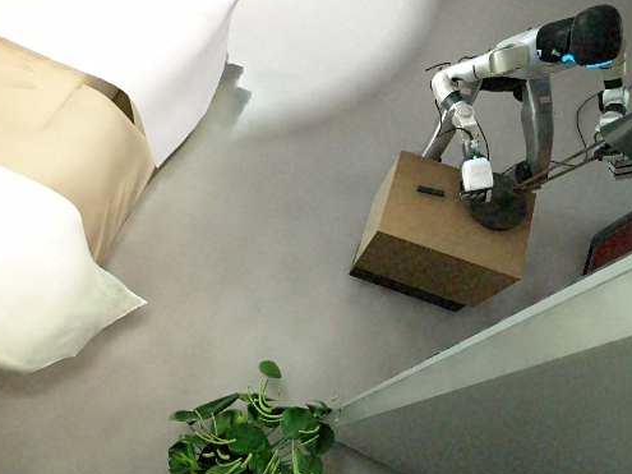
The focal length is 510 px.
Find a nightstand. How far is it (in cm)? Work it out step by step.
Location: (428, 239)
Endpoints: (370, 211), (523, 261)
Apparent span = sqrt((523 - 370)^2 + (261 - 211)^2) = 161 px
True span: about 52.3 cm
Distance from the camera = focal length * true span / apparent span = 510 * 52.3 / 161 = 165.7 cm
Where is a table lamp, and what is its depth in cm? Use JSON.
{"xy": [630, 129], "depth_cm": 105.1}
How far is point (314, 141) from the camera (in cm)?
228.2
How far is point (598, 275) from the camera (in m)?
0.446
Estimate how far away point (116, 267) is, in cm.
204.0
